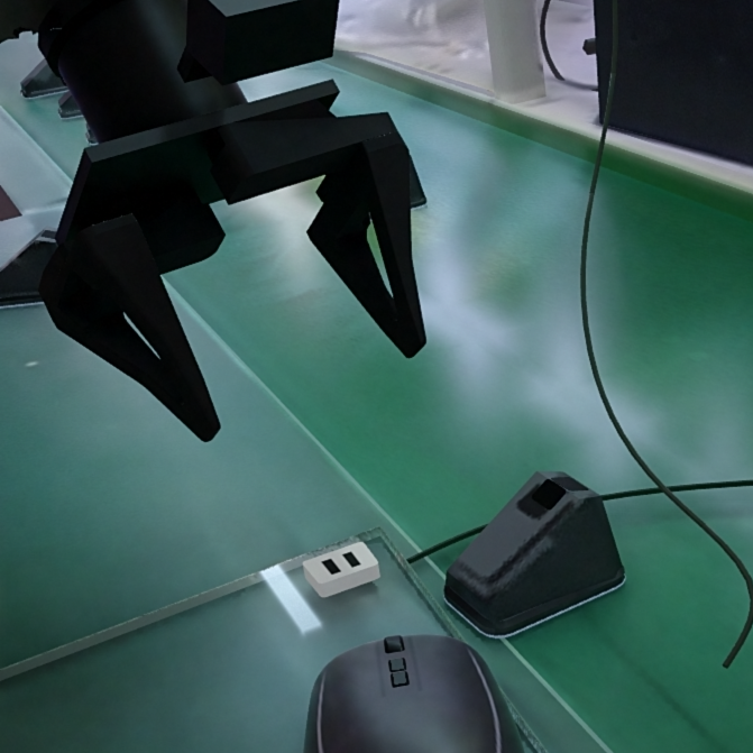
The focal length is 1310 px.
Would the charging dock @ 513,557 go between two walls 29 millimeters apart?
no

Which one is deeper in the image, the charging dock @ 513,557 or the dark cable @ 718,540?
The more distant is the charging dock.

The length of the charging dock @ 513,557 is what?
72 millimeters.

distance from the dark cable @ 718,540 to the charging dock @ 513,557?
I get 102 millimeters.

